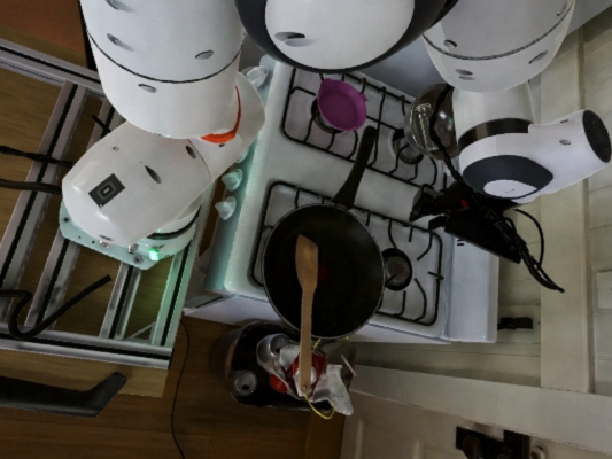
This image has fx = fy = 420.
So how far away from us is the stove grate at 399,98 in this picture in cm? 108.0
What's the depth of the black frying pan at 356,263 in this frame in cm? 88.7
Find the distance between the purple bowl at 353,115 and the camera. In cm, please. 97.7
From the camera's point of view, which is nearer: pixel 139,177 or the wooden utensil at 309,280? pixel 139,177
